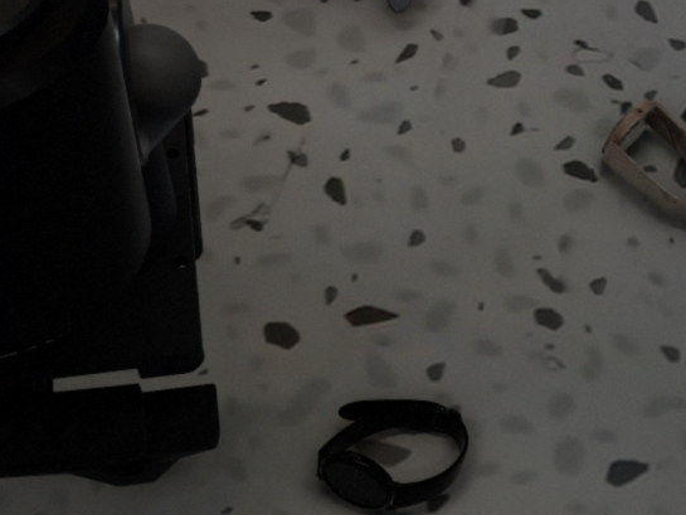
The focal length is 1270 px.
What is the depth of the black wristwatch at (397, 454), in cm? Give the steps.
Actual size ≈ 6.7 cm
Edges: (317, 454), (465, 454)
Size in the image = 465 - 317 = 148 px
Distance = focal length * actual size / size in the image = 1270 * 6.7 / 148 = 57.5 cm
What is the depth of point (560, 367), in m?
0.627
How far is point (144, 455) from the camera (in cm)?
38.0
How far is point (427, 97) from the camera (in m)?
0.712
